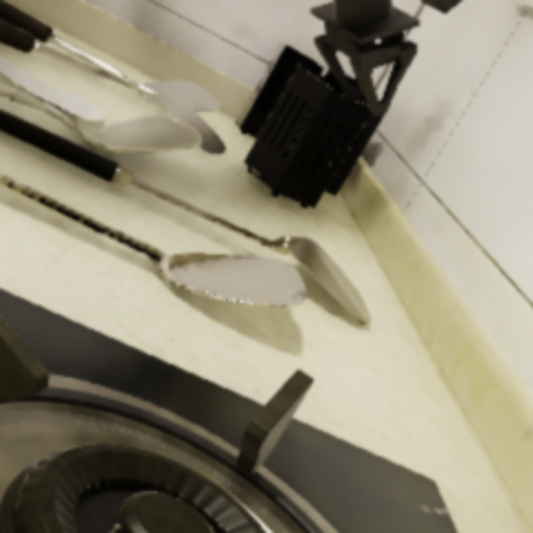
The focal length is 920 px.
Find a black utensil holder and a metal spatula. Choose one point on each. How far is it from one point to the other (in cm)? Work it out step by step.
Black utensil holder: at (286, 119), depth ≈ 104.4 cm
Metal spatula: at (303, 246), depth ≈ 74.4 cm
Difference in the image plane ≈ 16.4 cm
Depth difference = 104.4 - 74.4 = 30.0 cm
Total distance = √(difference in the image plane² + depth difference²) = √(16.4² + 30.0²) = 34.2 cm
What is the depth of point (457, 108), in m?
0.995
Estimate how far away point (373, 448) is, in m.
0.540
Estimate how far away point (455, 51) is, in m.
1.081
